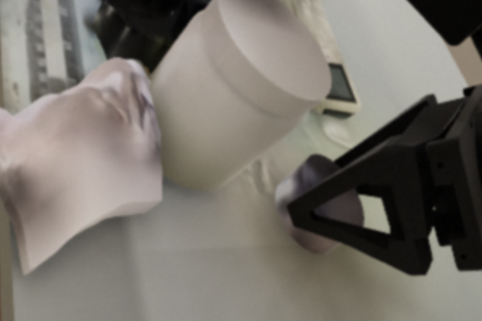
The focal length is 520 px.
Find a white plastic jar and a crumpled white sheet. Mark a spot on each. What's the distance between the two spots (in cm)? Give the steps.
White plastic jar: at (218, 131), depth ≈ 23.5 cm
Crumpled white sheet: at (86, 181), depth ≈ 21.2 cm
Difference across the image ≈ 5.9 cm
Depth difference = 23.5 - 21.2 = 2.3 cm
Distance = √(difference across the image² + depth difference²) = √(5.9² + 2.3²) = 6.3 cm
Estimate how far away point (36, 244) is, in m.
0.20
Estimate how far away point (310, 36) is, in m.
0.26
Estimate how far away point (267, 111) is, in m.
0.23
